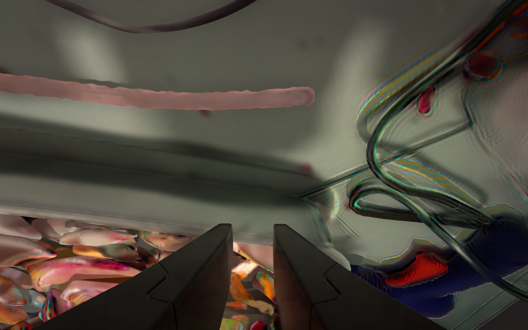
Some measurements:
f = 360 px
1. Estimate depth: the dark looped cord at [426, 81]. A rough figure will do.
0.14 meters.
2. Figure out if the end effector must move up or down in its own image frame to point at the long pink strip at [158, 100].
Up.
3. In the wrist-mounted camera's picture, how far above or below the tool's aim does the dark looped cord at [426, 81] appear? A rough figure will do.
0.04 meters up.
